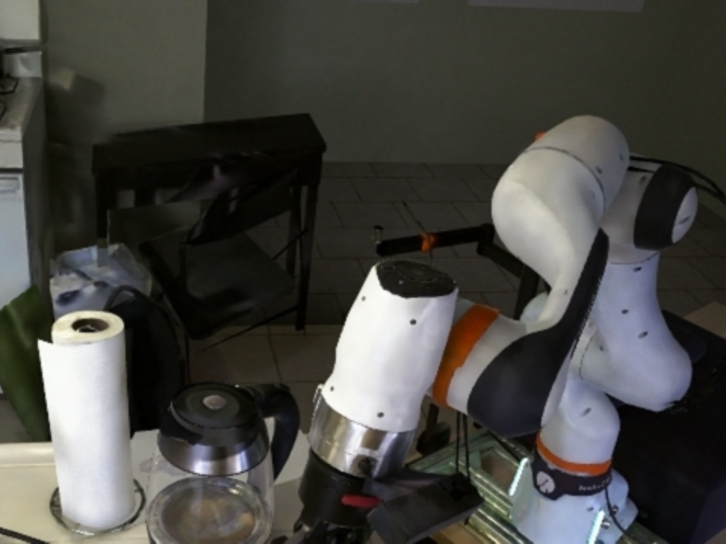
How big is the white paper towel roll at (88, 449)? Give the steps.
Physical size: about 29.5 cm
Edges: (79, 311), (93, 527)
Size in pixels = sqrt((93 - 79)^2 + (527 - 311)^2) = 216 px
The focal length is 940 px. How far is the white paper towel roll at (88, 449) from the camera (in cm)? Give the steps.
Distance from the camera = focal length * physical size / size in pixels = 940 * 29.5 / 216 = 128.4 cm
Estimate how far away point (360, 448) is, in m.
0.789
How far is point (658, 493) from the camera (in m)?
1.534
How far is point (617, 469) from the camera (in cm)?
158.8
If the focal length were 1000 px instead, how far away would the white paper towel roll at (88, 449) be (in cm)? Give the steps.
Distance from the camera = focal length * physical size / size in pixels = 1000 * 29.5 / 216 = 136.6 cm
